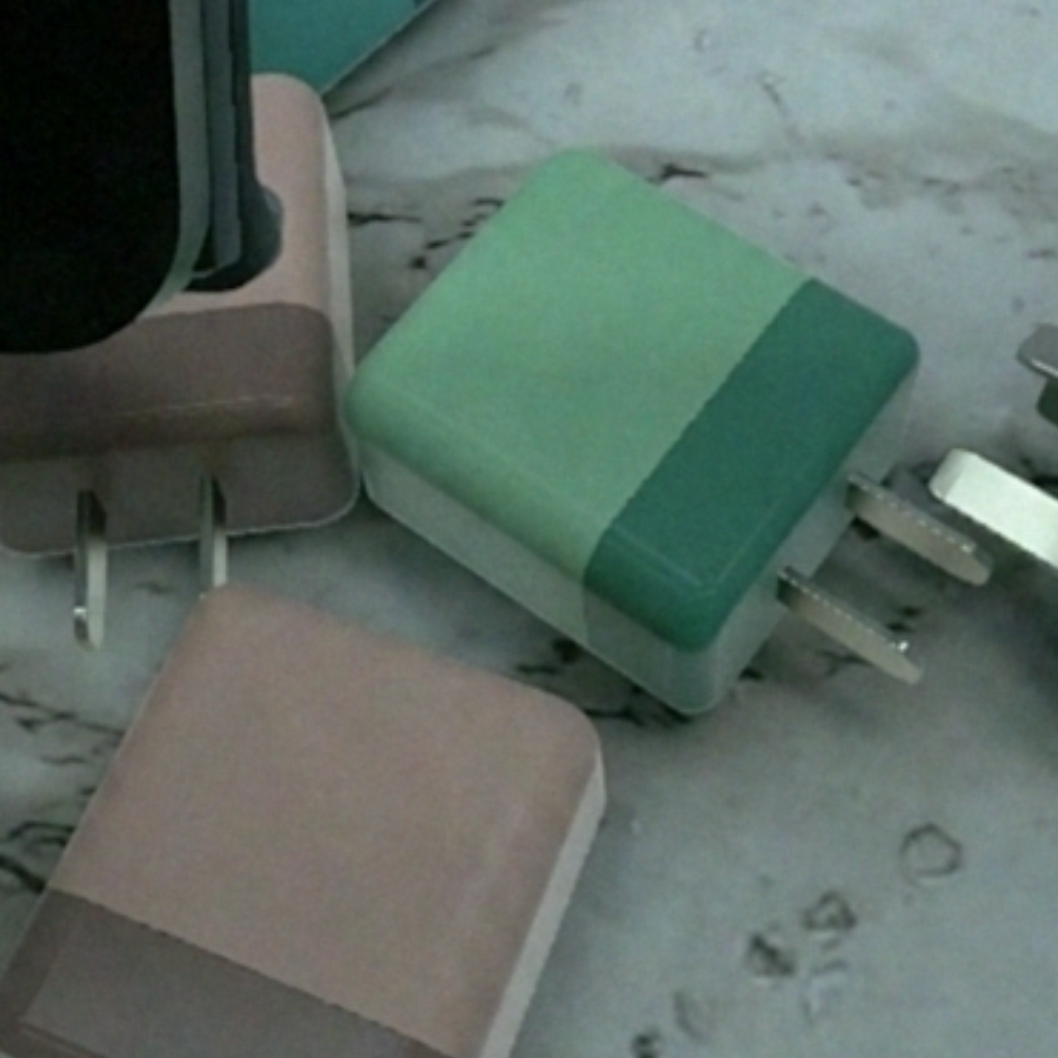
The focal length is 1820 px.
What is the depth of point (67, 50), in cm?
6.3
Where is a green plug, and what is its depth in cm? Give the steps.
Location: (539, 384)
Edges: (563, 631), (809, 274)
Size in the image = √((809 − 563)² + (631 − 274)²) = 434 px
Physical size ≈ 4.4 cm
Depth = focal length × physical size ÷ size in the image = 1820 × 4.4 ÷ 434 = 18.5 cm
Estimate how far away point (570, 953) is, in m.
0.177
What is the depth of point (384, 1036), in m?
0.148
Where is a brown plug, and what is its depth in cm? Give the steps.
Location: (244, 839)
Edges: (51, 876), (508, 1054)
Size in the image = √((508 − 51)² + (1054 − 876)²) = 490 px
Physical size ≈ 4.3 cm
Depth = focal length × physical size ÷ size in the image = 1820 × 4.3 ÷ 490 = 16.0 cm
